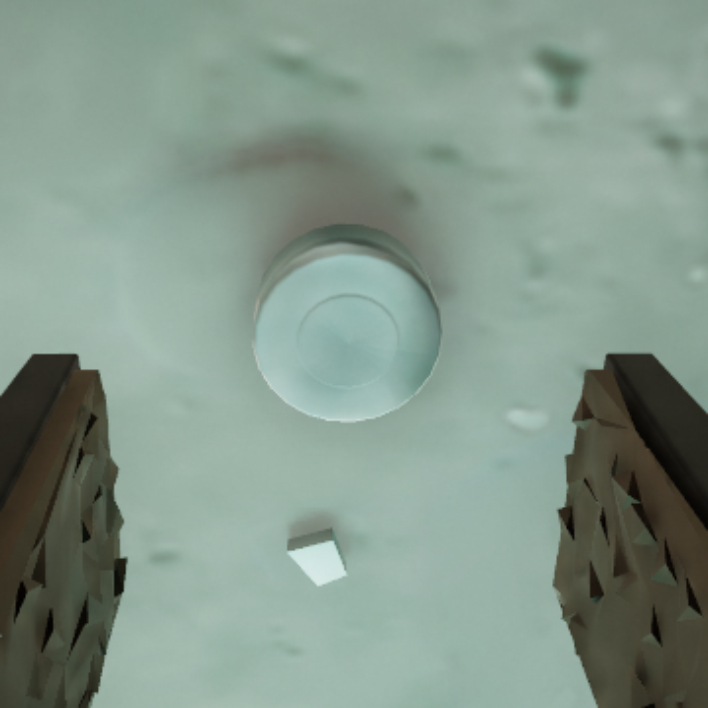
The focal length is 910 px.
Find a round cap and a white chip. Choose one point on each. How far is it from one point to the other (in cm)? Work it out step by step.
Round cap: at (321, 339), depth: about 10.8 cm
White chip: at (319, 567), depth: about 13.2 cm
Gap across the image: about 3.3 cm
Depth gap = 13.2 - 10.8 = 2.4 cm
Total distance = sqrt(gap across the image^2 + depth gap^2) = sqrt(3.3^2 + 2.4^2) = 4.1 cm
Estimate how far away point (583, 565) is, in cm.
7.9
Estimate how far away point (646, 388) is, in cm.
7.4
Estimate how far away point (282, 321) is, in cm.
10.7
